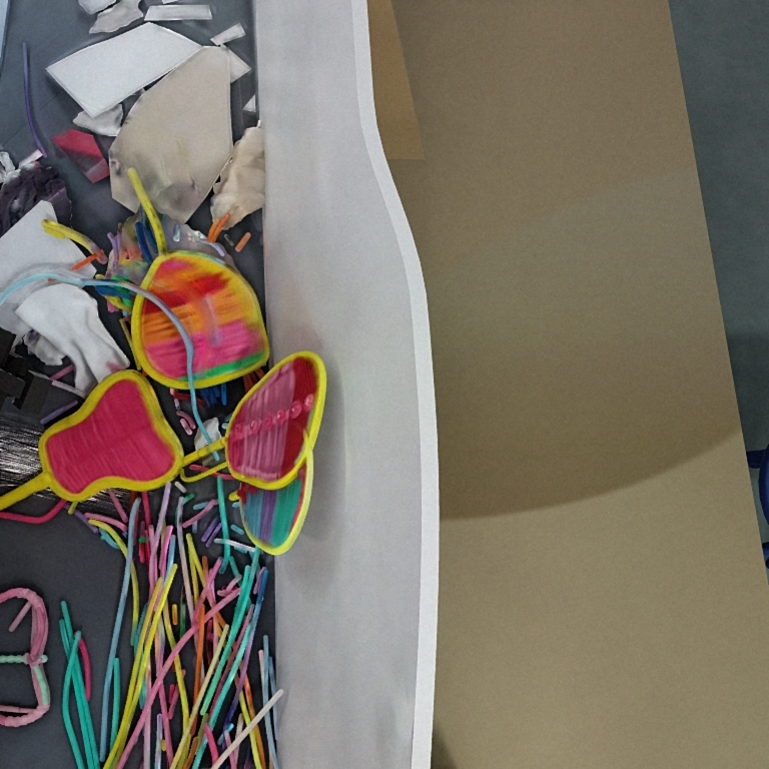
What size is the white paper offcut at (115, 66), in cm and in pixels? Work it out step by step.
Real size ≈ 18.0 cm
Edges: (69, 93), (176, 33)
Size in the image = √((176 − 69)² + (93 − 33)²) = 123 px
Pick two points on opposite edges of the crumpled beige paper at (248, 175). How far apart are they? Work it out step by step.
Real size ≈ 6.3 cm
Edges: (220, 175), (265, 175)
Size in the image = 265 − 220 = 45 px
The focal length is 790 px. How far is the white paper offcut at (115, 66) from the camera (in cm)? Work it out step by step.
Distance = focal length × real size ÷ size in the image = 790 × 18.0 ÷ 123 = 115.6 cm
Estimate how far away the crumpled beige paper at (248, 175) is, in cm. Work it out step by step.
Distance = focal length × real size ÷ size in the image = 790 × 6.3 ÷ 45 = 110.6 cm
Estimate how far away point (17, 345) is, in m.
1.026
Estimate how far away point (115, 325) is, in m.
1.060
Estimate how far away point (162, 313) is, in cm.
100.5
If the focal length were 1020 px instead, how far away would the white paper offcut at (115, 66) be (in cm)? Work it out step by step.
Distance = focal length × real size ÷ size in the image = 1020 × 18.0 ÷ 123 = 149.3 cm
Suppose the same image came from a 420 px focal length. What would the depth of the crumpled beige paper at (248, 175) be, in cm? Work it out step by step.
Distance = focal length × real size ÷ size in the image = 420 × 6.3 ÷ 45 = 58.8 cm
